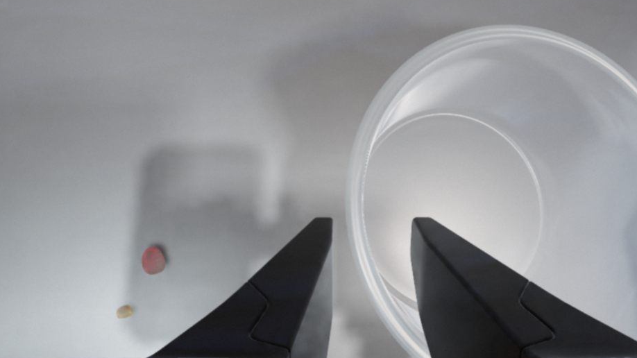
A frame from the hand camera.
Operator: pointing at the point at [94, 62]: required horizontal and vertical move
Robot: 0.101 m left / 0.026 m up
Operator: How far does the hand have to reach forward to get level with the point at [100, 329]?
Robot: ~0.041 m
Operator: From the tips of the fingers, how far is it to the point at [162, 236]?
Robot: ~0.098 m
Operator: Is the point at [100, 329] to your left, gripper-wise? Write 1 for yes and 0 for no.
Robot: 1
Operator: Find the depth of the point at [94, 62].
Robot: ~0.182 m
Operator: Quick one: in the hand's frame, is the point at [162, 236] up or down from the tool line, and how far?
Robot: 0.033 m down
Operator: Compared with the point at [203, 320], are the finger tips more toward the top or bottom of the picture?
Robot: top
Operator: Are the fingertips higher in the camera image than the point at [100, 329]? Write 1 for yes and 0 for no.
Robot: 1
